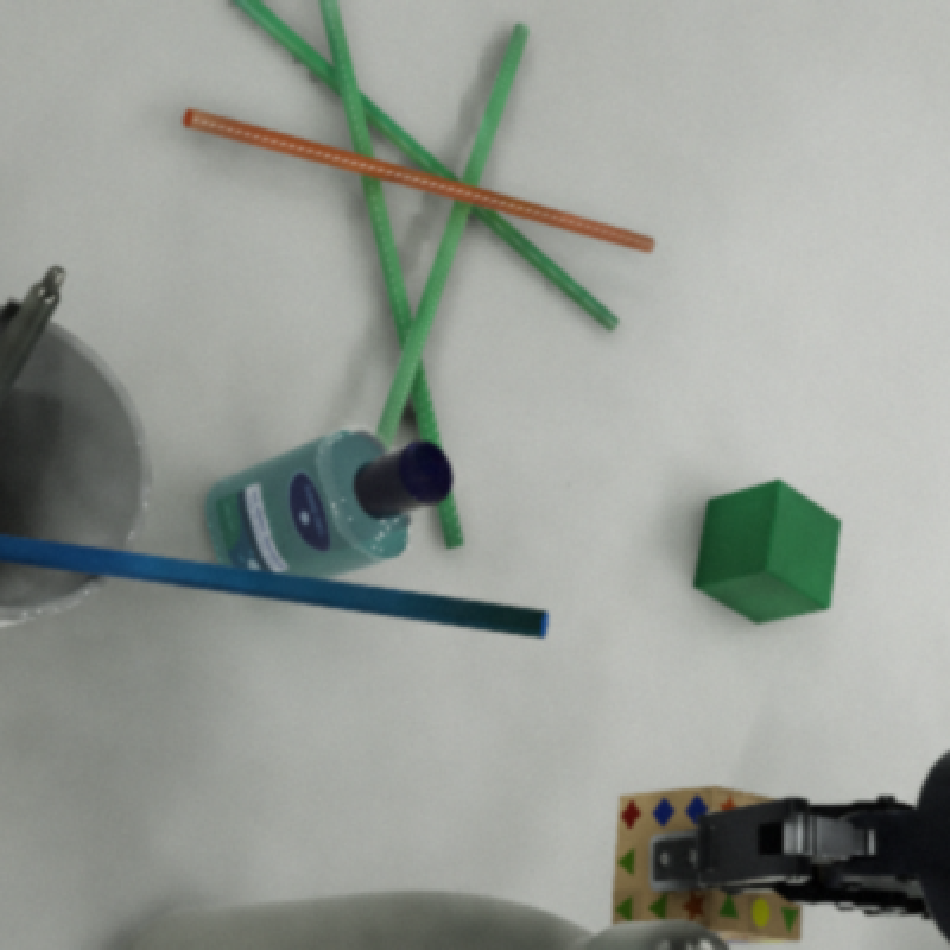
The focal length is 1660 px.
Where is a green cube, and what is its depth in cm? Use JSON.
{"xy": [768, 559], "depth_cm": 78.7}
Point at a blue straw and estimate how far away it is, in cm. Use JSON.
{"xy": [20, 554], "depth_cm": 48.5}
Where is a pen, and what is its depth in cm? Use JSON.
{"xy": [32, 307], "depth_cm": 47.8}
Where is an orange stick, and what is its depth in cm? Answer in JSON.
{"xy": [345, 162], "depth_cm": 69.1}
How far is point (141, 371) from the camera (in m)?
0.623
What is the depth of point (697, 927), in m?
0.418
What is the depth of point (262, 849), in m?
0.616
